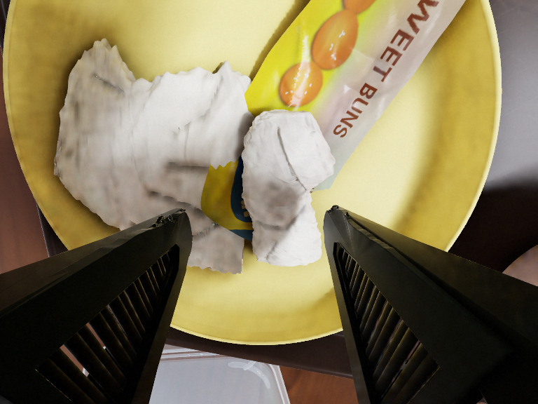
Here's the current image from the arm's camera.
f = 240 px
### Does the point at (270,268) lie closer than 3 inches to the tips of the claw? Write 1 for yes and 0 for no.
1

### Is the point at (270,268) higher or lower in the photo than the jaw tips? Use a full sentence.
In the photo, the point at (270,268) appears lower than the jaw tips.

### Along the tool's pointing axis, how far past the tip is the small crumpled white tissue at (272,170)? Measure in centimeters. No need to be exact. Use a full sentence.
Measured along the approach axis, the fingertips are short of the small crumpled white tissue at (272,170) by 2 centimeters.

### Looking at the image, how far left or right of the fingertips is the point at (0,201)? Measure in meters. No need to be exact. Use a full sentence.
Taken left-right from the claw, the point at (0,201) is located 0.16 meters to the left.

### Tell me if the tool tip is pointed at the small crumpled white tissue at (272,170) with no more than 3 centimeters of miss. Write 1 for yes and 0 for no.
1

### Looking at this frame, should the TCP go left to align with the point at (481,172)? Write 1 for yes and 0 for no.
0

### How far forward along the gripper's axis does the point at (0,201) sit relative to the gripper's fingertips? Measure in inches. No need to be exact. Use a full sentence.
Looking down the gripper's axis, the fingertips are behind the point at (0,201) by 2 inches.

